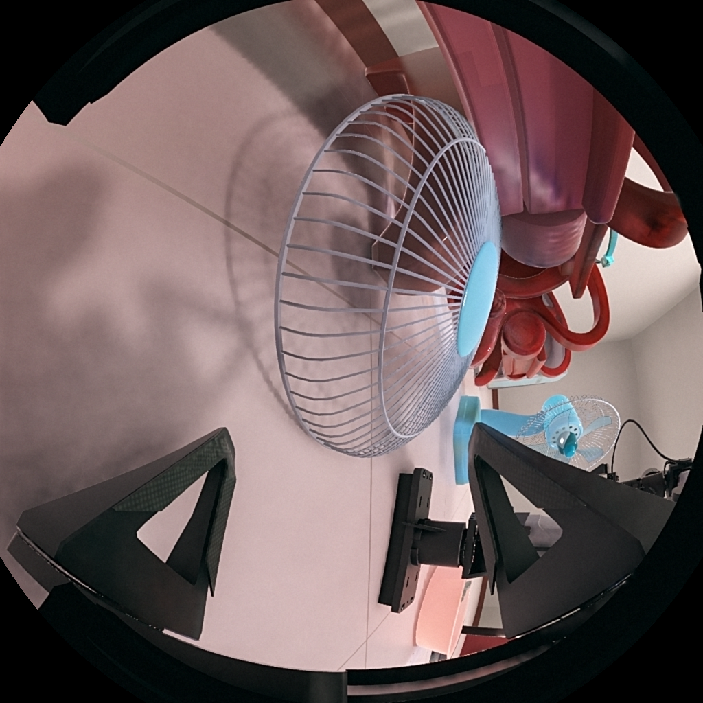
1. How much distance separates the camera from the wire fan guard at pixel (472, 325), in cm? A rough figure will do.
around 21 cm
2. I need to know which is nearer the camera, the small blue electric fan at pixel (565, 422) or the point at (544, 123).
the point at (544, 123)
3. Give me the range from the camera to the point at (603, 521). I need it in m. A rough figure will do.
around 0.03 m
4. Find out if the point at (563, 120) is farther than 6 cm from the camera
yep
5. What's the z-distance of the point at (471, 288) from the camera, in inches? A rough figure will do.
around 7 in
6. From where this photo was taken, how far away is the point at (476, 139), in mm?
around 167 mm
